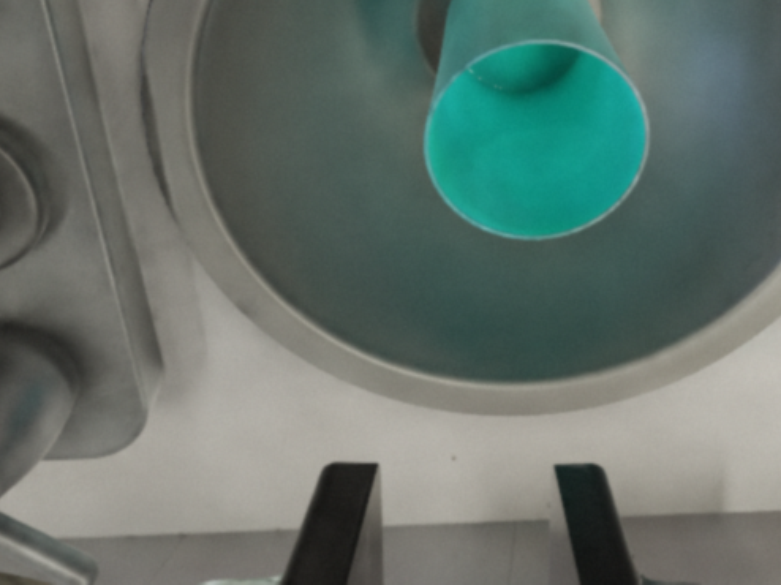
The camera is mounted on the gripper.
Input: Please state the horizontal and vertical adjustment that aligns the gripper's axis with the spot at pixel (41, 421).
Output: 9.2 centimeters to the left, then 2.4 centimeters down
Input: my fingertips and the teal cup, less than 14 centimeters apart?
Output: No
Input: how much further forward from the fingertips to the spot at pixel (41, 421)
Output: 10.3 centimeters
